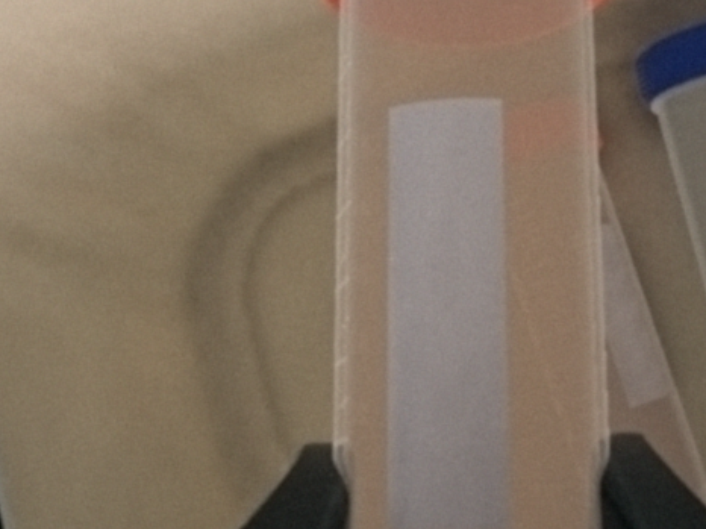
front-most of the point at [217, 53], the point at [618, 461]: the point at [618, 461]
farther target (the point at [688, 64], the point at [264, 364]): the point at [264, 364]
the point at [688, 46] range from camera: 248 millimetres
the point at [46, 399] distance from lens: 241 millimetres
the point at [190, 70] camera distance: 250 millimetres
